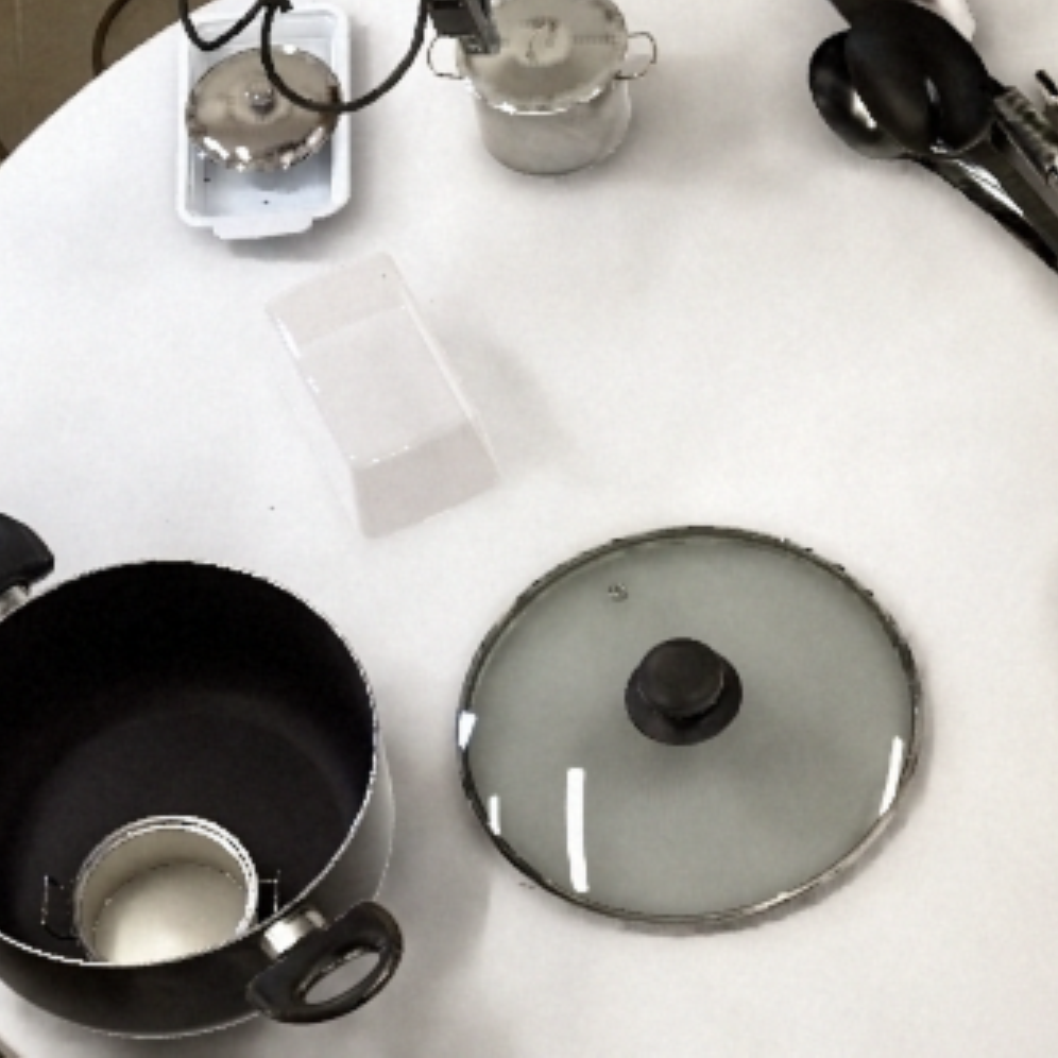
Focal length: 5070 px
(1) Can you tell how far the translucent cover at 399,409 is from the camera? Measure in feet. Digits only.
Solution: 9.0
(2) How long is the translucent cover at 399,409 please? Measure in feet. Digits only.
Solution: 0.5
